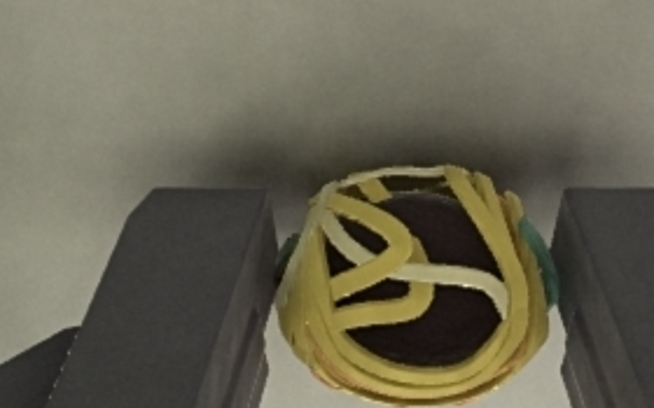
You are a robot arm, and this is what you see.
### Given the surface at (106, 201) and the surface at (512, 406), return the one farther from the camera.
The surface at (512, 406)

### depth of the surface at (40, 227)
11.2 centimetres

### From where the camera is, is the surface at (351, 171) the more distant one compared to the surface at (50, 315)? Return a boolean.
False

### how far away is the surface at (351, 171) from the surface at (40, 227)
5.0 centimetres

### What's the camera's distance to the surface at (3, 117)?
9.7 centimetres

